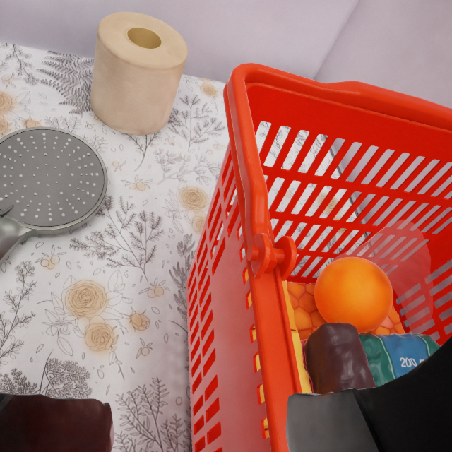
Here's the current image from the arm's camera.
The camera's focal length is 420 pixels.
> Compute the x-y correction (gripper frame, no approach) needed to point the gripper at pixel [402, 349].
Right 169 mm / down 154 mm
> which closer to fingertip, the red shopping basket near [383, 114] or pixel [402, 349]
The red shopping basket near [383, 114]
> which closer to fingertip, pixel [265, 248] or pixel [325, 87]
Pixel [265, 248]
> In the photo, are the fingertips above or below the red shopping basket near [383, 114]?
Below
